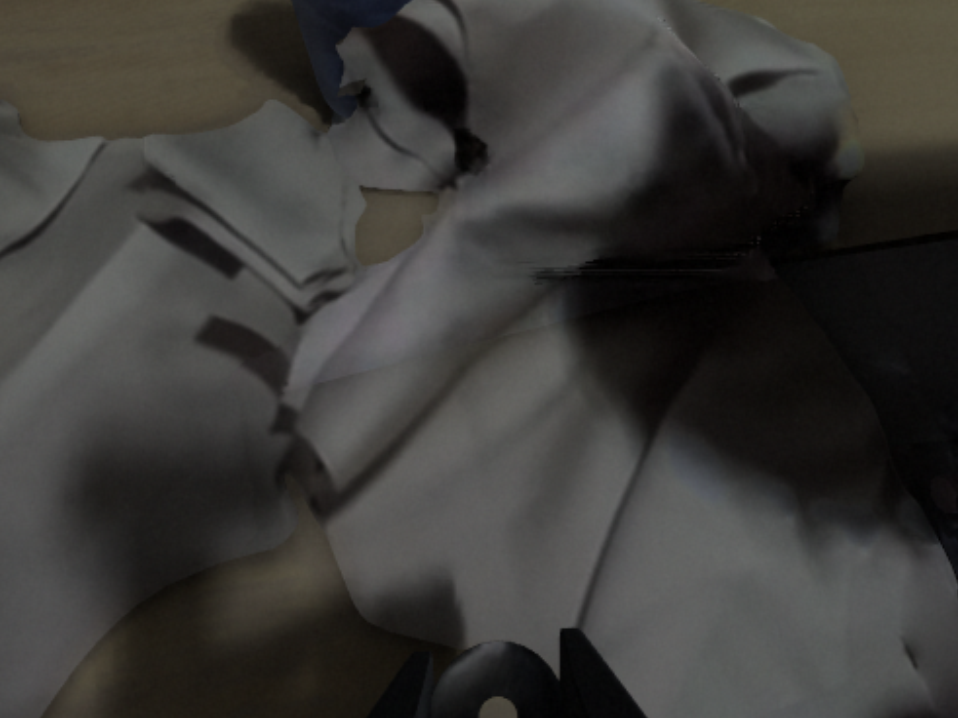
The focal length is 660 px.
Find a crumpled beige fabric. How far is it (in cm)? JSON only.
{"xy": [781, 558], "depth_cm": 16.5}
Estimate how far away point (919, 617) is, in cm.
16.0
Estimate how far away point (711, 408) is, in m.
0.18
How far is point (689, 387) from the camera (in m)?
0.18
